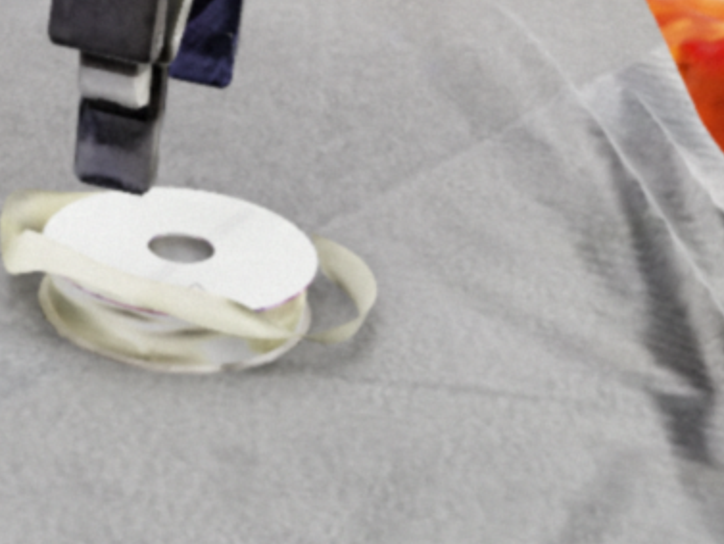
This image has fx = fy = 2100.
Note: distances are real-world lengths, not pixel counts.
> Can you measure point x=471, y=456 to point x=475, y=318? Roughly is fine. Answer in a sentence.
The direct distance between point x=471, y=456 and point x=475, y=318 works out to 3 inches.
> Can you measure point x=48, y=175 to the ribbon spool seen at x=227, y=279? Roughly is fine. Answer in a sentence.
The direct distance between point x=48, y=175 and the ribbon spool seen at x=227, y=279 works out to 5 inches.
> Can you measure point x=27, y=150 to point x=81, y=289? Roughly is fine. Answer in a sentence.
The direct distance between point x=27, y=150 and point x=81, y=289 works out to 5 inches.
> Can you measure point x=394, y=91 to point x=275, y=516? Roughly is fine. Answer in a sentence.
The direct distance between point x=394, y=91 and point x=275, y=516 works out to 12 inches.
